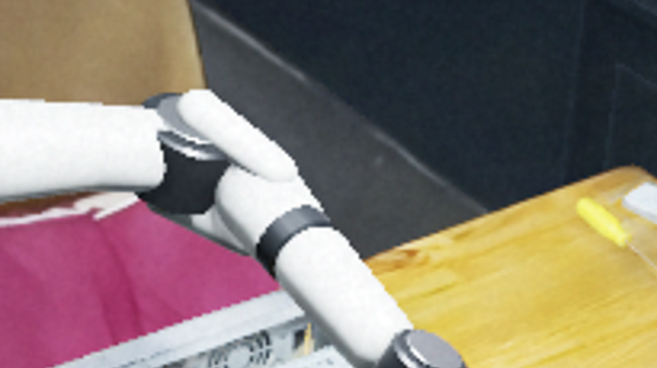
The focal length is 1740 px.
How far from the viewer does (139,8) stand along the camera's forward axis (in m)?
2.681

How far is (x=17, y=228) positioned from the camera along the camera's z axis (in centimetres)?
265.0

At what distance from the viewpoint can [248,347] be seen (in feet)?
6.001

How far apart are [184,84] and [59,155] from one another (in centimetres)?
138.8

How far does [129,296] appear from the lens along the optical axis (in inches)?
98.69

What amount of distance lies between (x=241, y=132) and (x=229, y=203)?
0.185ft

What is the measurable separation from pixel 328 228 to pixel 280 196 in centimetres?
4.6

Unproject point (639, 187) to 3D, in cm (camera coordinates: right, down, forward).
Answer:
(41.4, 0.4, 230.3)

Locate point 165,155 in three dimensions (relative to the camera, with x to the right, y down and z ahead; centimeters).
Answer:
(-12.7, -2.2, 137.0)

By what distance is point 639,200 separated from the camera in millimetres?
2278

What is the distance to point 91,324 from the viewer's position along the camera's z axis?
244.9 centimetres

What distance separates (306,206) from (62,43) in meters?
1.389

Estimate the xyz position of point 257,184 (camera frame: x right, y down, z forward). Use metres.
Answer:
(-0.055, 0.000, 1.370)

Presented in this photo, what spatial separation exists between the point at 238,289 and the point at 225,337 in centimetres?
74.0

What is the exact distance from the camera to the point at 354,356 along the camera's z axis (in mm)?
1291

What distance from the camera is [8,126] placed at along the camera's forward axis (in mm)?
1289

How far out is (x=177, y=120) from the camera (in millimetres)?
1388
